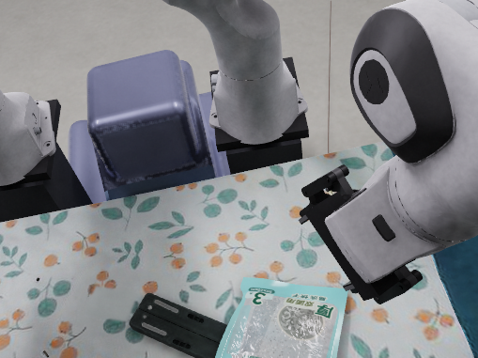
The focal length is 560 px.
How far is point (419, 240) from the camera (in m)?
0.44
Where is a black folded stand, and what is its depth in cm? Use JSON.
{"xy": [172, 321], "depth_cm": 85.2}
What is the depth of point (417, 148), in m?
0.39
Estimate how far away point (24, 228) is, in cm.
102.9
